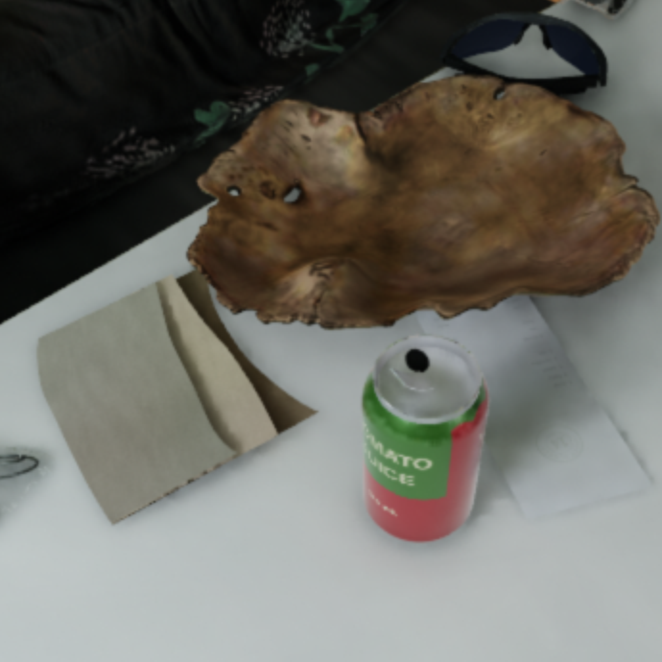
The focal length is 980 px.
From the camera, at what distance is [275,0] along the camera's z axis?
4.008 feet

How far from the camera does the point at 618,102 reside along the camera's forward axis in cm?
84.0

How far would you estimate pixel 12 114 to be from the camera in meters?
1.016

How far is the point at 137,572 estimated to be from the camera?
0.566m

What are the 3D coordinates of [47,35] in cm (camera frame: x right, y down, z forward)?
(-29.7, -30.4, 103.3)

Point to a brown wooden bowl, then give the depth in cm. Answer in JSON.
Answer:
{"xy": [519, 181], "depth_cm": 74.5}

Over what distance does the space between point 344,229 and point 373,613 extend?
29.7 centimetres

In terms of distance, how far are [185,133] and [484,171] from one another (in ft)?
1.608

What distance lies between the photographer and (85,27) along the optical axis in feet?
3.450

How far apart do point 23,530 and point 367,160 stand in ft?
1.202

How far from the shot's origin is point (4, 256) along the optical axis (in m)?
1.058

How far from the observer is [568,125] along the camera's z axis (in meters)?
0.744

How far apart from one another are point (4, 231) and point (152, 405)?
506 mm

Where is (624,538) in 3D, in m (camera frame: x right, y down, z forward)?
(0.170, 0.122, 0.574)

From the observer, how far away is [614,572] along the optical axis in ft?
1.835
